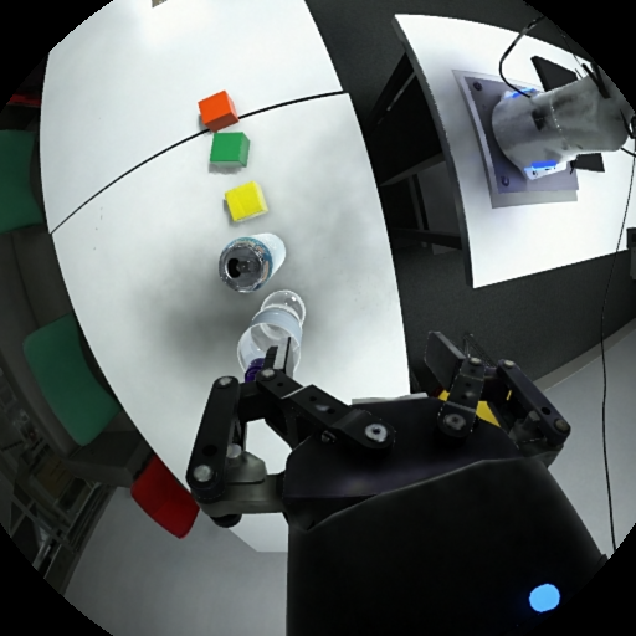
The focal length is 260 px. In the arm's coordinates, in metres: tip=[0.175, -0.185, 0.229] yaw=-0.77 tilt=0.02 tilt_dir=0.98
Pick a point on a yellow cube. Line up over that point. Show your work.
Yellow cube: at (247, 203)
Spot straight below the gripper: (330, 267)
Offset right in the image ≈ -0.126 m
Offset up in the image ≈ 0.113 m
Image right, in the arm's axes = (cos(yaw), sin(yaw)) = (cos(-0.77), sin(-0.77)) = (0.718, -0.696)
Image up, in the arm's axes = (-sin(yaw), cos(yaw)) = (0.696, 0.718)
Move = offset right × image right + offset up × image up = -0.126 × (0.718, -0.696) + 0.113 × (0.696, 0.718) = (-0.012, 0.169) m
New position = tip + move = (0.175, -0.185) + (-0.012, 0.169) = (0.163, -0.016) m
Distance to move = √((-0.012)² + 0.169²) = 0.169 m
Lined up before moving (within 0.02 m)? 0.169 ≥ 0.02, so no
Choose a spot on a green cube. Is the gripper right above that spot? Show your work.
Green cube: at (236, 149)
Spot straight below the gripper: (330, 267)
Offset right in the image ≈ -0.143 m
Offset up in the image ≈ 0.202 m
Image right, in the arm's axes = (cos(yaw), sin(yaw)) = (cos(-0.77), sin(-0.77)) = (0.718, -0.696)
Image up, in the arm's axes = (-sin(yaw), cos(yaw)) = (0.696, 0.718)
Move = offset right × image right + offset up × image up = -0.143 × (0.718, -0.696) + 0.202 × (0.696, 0.718) = (0.038, 0.245) m
New position = tip + move = (0.175, -0.185) + (0.038, 0.245) = (0.213, 0.060) m
Distance to move = √(0.038² + 0.245²) = 0.248 m
Lined up (within 0.02 m)? 0.248 ≥ 0.02, so no
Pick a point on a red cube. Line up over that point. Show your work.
Red cube: at (224, 114)
Spot straight below the gripper: (330, 267)
Offset right in the image ≈ -0.164 m
Offset up in the image ≈ 0.268 m
Image right, in the arm's axes = (cos(yaw), sin(yaw)) = (cos(-0.77), sin(-0.77)) = (0.718, -0.696)
Image up, in the arm's axes = (-sin(yaw), cos(yaw)) = (0.696, 0.718)
Move = offset right × image right + offset up × image up = -0.164 × (0.718, -0.696) + 0.268 × (0.696, 0.718) = (0.069, 0.307) m
New position = tip + move = (0.175, -0.185) + (0.069, 0.307) = (0.244, 0.122) m
Distance to move = √(0.069² + 0.307²) = 0.315 m
Lined up before moving (within 0.02 m)? 0.315 ≥ 0.02, so no
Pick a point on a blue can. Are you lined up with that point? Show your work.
Blue can: at (242, 258)
Spot straight below the gripper: (330, 267)
Offset right in the image ≈ -0.107 m
Offset up in the image ≈ 0.040 m
Image right, in the arm's axes = (cos(yaw), sin(yaw)) = (cos(-0.77), sin(-0.77)) = (0.718, -0.696)
Image up, in the arm's axes = (-sin(yaw), cos(yaw)) = (0.696, 0.718)
Move = offset right × image right + offset up × image up = -0.107 × (0.718, -0.696) + 0.040 × (0.696, 0.718) = (-0.049, 0.103) m
New position = tip + move = (0.175, -0.185) + (-0.049, 0.103) = (0.126, -0.082) m
Distance to move = √((-0.049)² + 0.103²) = 0.114 m
Lined up (within 0.02 m)? 0.114 ≥ 0.02, so no
